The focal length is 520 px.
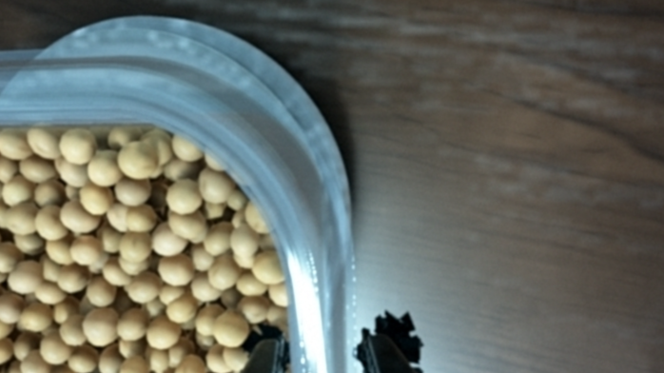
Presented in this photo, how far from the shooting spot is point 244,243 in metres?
0.099

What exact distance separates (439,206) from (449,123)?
0.033 metres

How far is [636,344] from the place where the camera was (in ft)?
0.686

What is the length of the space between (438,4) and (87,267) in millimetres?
145

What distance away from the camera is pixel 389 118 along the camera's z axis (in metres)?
0.202

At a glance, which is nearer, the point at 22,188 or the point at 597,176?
the point at 22,188

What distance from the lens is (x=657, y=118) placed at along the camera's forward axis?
0.188m

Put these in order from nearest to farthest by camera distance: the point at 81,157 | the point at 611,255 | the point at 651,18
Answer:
the point at 81,157
the point at 651,18
the point at 611,255

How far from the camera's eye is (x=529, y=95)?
0.631ft

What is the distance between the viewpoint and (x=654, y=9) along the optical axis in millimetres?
180

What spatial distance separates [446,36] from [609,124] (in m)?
0.066

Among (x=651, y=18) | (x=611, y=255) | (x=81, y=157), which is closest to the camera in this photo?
(x=81, y=157)

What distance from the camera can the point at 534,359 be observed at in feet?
0.712

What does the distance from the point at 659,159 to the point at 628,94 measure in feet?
0.087

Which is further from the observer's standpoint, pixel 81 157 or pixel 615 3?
pixel 615 3

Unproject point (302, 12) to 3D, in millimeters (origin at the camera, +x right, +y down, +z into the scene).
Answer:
(-11, -65, 197)

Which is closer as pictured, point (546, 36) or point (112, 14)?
point (546, 36)

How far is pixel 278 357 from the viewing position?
0.260ft

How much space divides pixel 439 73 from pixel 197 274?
0.125 meters

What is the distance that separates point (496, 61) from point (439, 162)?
42mm

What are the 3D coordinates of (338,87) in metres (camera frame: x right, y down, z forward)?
(0.002, -0.038, 0.202)

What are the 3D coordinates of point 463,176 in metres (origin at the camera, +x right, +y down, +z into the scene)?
(0.051, -0.004, 0.203)

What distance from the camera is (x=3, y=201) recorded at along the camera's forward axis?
4.31 inches
